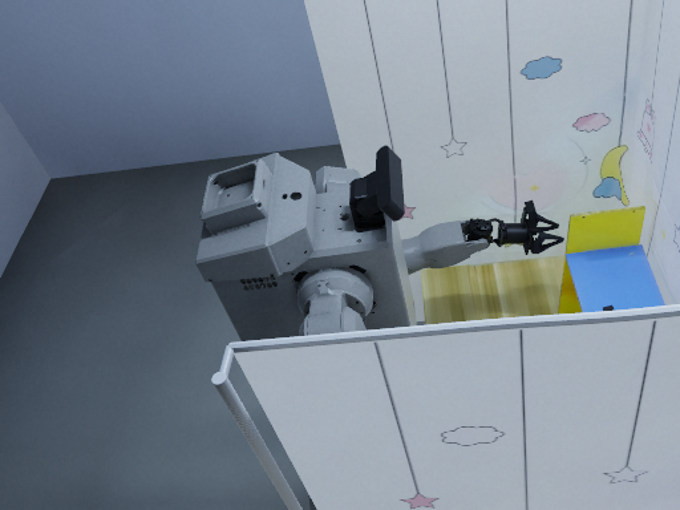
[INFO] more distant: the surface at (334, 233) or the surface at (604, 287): The surface at (604, 287)
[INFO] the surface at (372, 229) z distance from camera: 1.4 m
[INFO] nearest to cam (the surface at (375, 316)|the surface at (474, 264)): The surface at (375, 316)
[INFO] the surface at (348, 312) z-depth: 1.4 m
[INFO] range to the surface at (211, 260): 1.4 m
